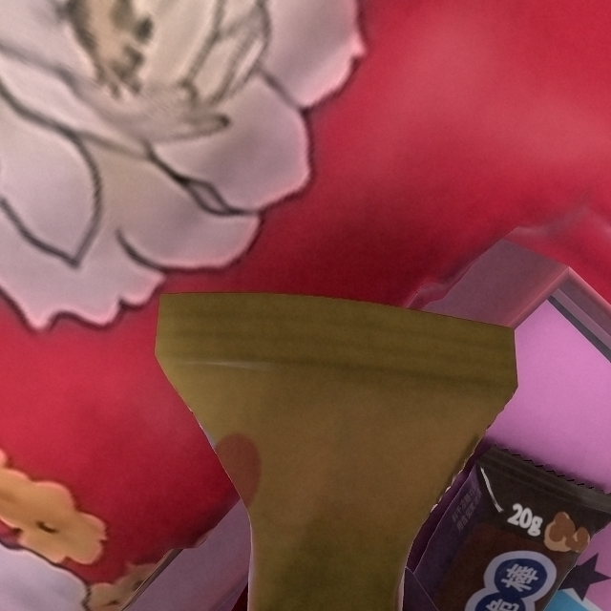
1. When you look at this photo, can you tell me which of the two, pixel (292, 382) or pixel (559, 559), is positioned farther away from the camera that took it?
pixel (559, 559)
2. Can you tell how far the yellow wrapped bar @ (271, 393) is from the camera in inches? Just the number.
2.8
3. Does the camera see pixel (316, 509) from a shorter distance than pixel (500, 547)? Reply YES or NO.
YES
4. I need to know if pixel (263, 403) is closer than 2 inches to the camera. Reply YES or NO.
NO
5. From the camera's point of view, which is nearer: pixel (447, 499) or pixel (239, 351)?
pixel (239, 351)
